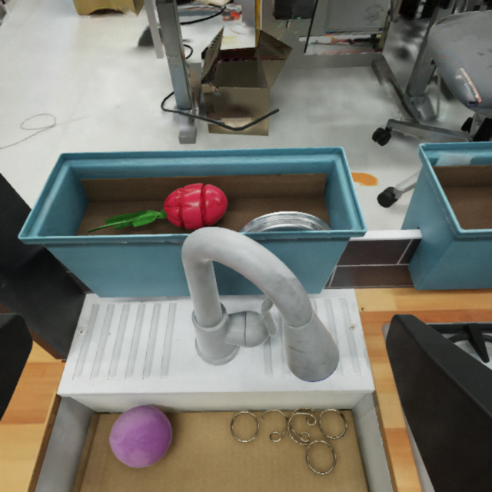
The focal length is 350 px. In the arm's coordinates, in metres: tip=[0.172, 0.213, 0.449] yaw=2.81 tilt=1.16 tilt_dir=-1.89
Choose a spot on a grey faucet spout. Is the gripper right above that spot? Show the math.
Grey faucet spout: pixel (304, 346)
Where the gripper would land: (248, 464)
Error right in the image ≈ 0.040 m
Error up in the image ≈ 0.042 m
Image right, in the arm's axes = (cos(yaw), sin(yaw)) = (cos(2.81), sin(2.81)) = (-0.946, 0.326)
Image up, in the arm's axes = (-sin(yaw), cos(yaw)) = (-0.326, -0.946)
Move = error right * image right + error up * image up = 0.040 * (-0.946, 0.326) + 0.042 * (-0.326, -0.946) = (-0.052, -0.027) m
Goal = tip + move = (0.172, 0.213) + (-0.052, -0.027) = (0.120, 0.186) m
Length of the move = sqrt((-0.052)^2 + (-0.027)^2) = 0.059 m
Lined up (within 0.02 m)? 0.059 >= 0.02, so no
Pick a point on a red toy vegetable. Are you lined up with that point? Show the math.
Red toy vegetable: pixel (179, 205)
Where the gripper would land: (248, 464)
Error right in the image ≈ -0.053 m
Error up in the image ≈ 0.172 m
Image right, in the arm's axes = (cos(yaw), sin(yaw)) = (cos(2.81), sin(2.81)) = (-0.946, 0.326)
Image up, in the arm's axes = (-sin(yaw), cos(yaw)) = (-0.326, -0.946)
Move = error right * image right + error up * image up = -0.053 * (-0.946, 0.326) + 0.172 * (-0.326, -0.946) = (-0.006, -0.180) m
Goal = tip + move = (0.172, 0.213) + (-0.006, -0.180) = (0.166, 0.033) m
Length of the move = sqrt((-0.006)^2 + (-0.180)^2) = 0.180 m
Lined up (within 0.02 m)? 0.180 >= 0.02, so no
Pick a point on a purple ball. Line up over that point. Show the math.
Purple ball: pixel (136, 442)
Where the gripper would land: (248, 464)
Error right in the image ≈ -0.118 m
Error up in the image ≈ 0.017 m
Image right, in the arm's axes = (cos(yaw), sin(yaw)) = (cos(2.81), sin(2.81)) = (-0.946, 0.326)
Image up, in the arm's axes = (-sin(yaw), cos(yaw)) = (-0.326, -0.946)
Move = error right * image right + error up * image up = -0.118 * (-0.946, 0.326) + 0.017 * (-0.326, -0.946) = (0.106, -0.055) m
Goal = tip + move = (0.172, 0.213) + (0.106, -0.055) = (0.278, 0.158) m
Length of the move = sqrt(0.106^2 + (-0.055)^2) = 0.119 m
Already lined up (within 0.02 m)? 0.119 >= 0.02, so no
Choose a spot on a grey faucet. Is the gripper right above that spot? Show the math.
Grey faucet: pixel (215, 343)
Where the gripper would land: (248, 464)
Error right in the image ≈ -0.027 m
Error up in the image ≈ 0.089 m
Image right, in the arm's axes = (cos(yaw), sin(yaw)) = (cos(2.81), sin(2.81)) = (-0.946, 0.326)
Image up, in the arm's axes = (-sin(yaw), cos(yaw)) = (-0.326, -0.946)
Move = error right * image right + error up * image up = -0.027 * (-0.946, 0.326) + 0.089 * (-0.326, -0.946) = (-0.003, -0.093) m
Goal = tip + move = (0.172, 0.213) + (-0.003, -0.093) = (0.169, 0.120) m
Length of the move = sqrt((-0.003)^2 + (-0.093)^2) = 0.093 m
Lined up (within 0.02 m)? 0.093 >= 0.02, so no
